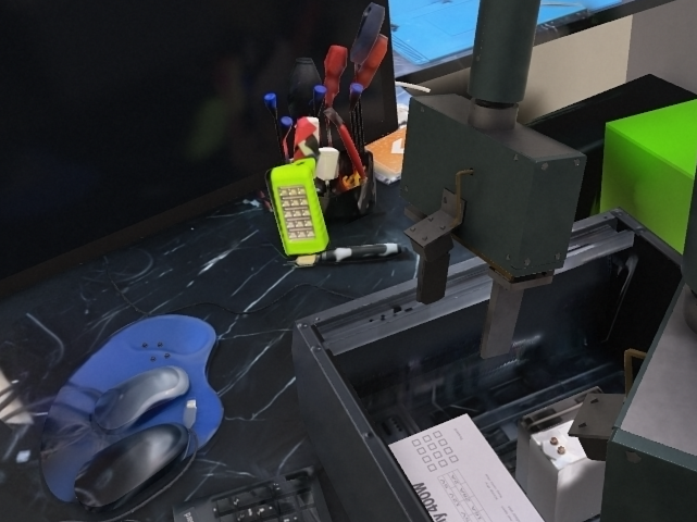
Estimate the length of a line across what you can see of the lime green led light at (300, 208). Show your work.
Actual size ≈ 6.4 cm
Opposite edges: (275, 215), (319, 203)
Size in the image = √((319 − 275)² + (215 − 203)²) = 46 px
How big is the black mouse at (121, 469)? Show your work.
Actual size ≈ 13.2 cm
Opposite edges: (78, 499), (186, 427)
Size in the image = √((186 − 78)² + (499 − 427)²) = 130 px
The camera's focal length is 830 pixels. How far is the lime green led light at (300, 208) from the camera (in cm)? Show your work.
Distance = focal length × actual size ÷ size in the image = 830 × 6.4 ÷ 46 = 115.5 cm
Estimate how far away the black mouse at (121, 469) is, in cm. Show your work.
Distance = focal length × actual size ÷ size in the image = 830 × 13.2 ÷ 130 = 84.3 cm
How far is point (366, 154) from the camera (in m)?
1.26
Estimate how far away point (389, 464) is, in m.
0.63
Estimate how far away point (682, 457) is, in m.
0.27
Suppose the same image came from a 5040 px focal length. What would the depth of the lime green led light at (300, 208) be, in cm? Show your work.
Distance = focal length × actual size ÷ size in the image = 5040 × 6.4 ÷ 46 = 701.2 cm
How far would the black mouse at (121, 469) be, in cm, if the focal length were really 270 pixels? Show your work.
Distance = focal length × actual size ÷ size in the image = 270 × 13.2 ÷ 130 = 27.4 cm
